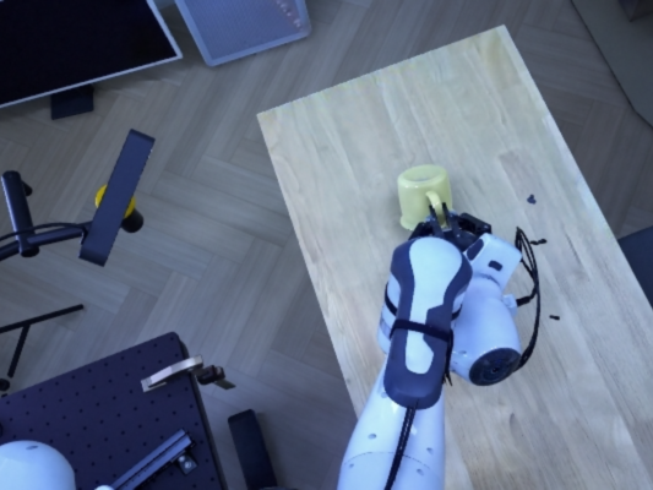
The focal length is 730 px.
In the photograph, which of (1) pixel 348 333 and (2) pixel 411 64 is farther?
(2) pixel 411 64

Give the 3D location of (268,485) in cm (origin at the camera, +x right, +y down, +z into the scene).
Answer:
(-14.5, 60.4, 183.6)

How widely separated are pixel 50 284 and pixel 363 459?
65.12 inches

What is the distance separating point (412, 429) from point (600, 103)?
1621mm

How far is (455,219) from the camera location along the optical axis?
115.4cm

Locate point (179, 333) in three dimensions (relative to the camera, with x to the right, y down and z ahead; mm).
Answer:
(-412, 249, 2042)

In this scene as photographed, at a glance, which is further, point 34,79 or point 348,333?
point 34,79

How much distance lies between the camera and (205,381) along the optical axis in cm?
127.1

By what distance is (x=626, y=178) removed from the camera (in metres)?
2.014

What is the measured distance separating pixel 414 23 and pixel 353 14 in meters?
0.198

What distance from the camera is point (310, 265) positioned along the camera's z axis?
131.7cm

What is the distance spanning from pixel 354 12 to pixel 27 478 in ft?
6.211

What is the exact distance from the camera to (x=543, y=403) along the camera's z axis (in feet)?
3.882

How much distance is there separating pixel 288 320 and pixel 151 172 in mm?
649

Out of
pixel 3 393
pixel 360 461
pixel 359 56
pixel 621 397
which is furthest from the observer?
pixel 359 56

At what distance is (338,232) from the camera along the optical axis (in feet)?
4.368

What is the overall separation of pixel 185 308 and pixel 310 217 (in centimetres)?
83.9

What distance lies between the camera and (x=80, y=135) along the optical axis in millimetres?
2315

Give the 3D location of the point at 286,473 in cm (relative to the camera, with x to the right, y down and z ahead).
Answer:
(-10.4, 58.5, 187.4)

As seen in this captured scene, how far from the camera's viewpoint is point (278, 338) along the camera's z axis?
1.997 m

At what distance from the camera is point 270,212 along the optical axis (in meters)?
2.129

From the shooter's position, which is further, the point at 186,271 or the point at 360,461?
the point at 186,271

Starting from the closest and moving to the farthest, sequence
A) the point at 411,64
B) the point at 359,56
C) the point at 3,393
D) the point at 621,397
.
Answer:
the point at 621,397 → the point at 411,64 → the point at 3,393 → the point at 359,56
